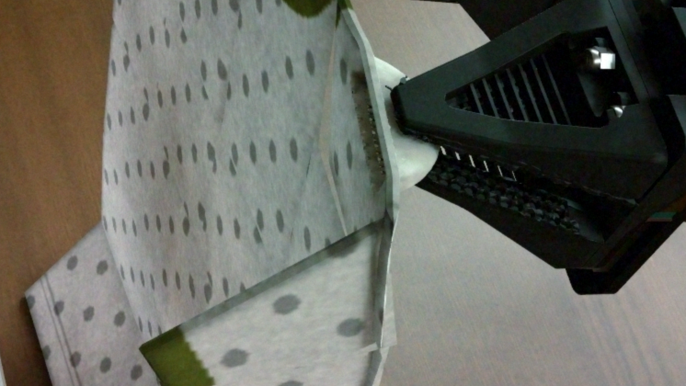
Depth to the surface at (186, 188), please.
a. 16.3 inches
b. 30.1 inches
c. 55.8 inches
b
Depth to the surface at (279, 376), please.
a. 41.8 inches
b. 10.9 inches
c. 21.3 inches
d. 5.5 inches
c
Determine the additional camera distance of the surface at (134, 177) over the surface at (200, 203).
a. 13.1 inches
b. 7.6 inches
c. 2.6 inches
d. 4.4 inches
d
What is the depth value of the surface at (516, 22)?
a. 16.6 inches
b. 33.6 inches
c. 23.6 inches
c
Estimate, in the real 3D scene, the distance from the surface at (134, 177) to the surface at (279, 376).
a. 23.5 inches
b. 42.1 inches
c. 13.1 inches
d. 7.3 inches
c
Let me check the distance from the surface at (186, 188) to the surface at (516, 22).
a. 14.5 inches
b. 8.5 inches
b
